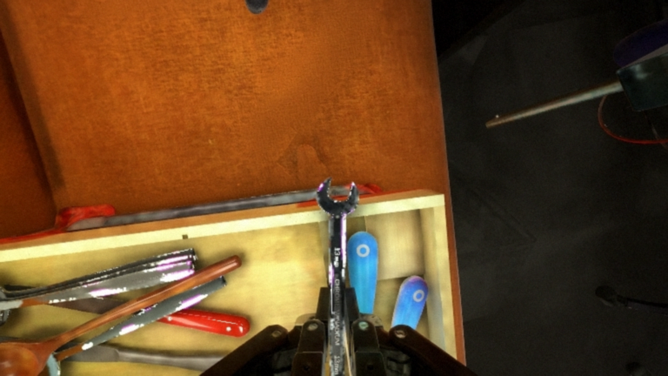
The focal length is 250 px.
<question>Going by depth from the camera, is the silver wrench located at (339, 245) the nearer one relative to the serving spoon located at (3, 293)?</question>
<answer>Yes.</answer>
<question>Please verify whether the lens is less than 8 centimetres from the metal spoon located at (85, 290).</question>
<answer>No.</answer>
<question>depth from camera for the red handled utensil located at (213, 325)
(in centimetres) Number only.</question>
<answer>21.1</answer>
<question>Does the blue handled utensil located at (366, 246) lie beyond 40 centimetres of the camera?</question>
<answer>No.</answer>
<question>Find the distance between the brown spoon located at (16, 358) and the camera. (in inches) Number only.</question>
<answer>8.1</answer>
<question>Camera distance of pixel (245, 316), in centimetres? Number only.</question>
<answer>22.1</answer>
